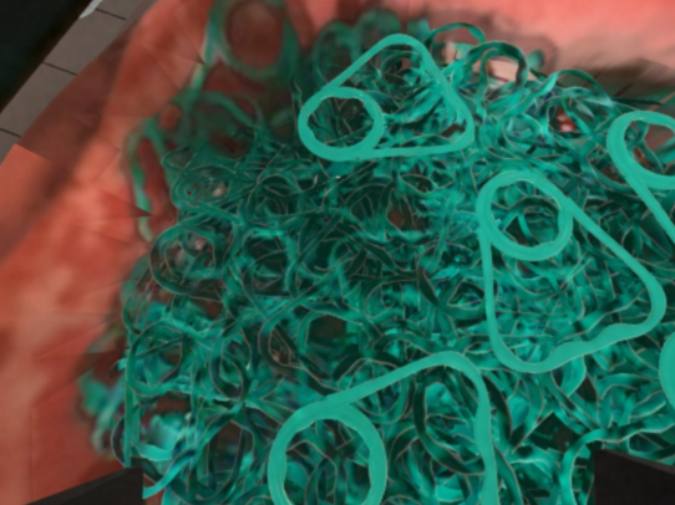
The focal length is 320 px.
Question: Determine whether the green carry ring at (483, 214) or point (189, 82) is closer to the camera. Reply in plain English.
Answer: Comparing how far the green carry ring at (483, 214) and point (189, 82) are from the camera, the nearer is the green carry ring at (483, 214).

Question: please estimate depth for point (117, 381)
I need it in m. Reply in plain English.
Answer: Point (117, 381) sits 0.174 meters from the camera.

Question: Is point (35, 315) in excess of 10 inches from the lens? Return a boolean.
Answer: False

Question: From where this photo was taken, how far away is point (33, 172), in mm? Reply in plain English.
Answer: From the viewpoint of this photo, point (33, 172) is 142 millimeters away.

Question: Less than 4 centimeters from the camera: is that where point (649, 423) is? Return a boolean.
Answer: False

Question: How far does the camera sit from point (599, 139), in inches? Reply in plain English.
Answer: The z-distance from the camera to point (599, 139) is 4.7 inches.

